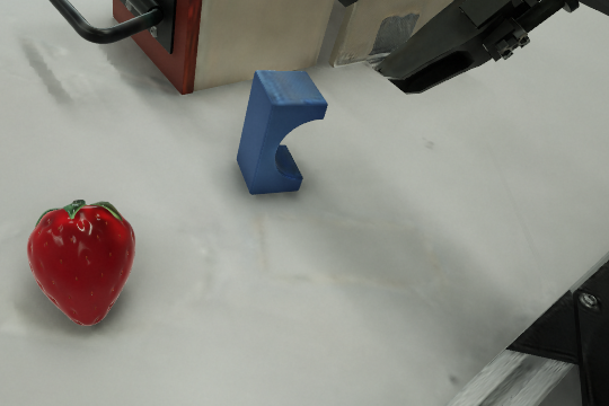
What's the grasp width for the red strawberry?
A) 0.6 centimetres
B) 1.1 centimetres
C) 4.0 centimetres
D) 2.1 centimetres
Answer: C
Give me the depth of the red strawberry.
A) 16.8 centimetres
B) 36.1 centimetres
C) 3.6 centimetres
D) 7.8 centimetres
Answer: A
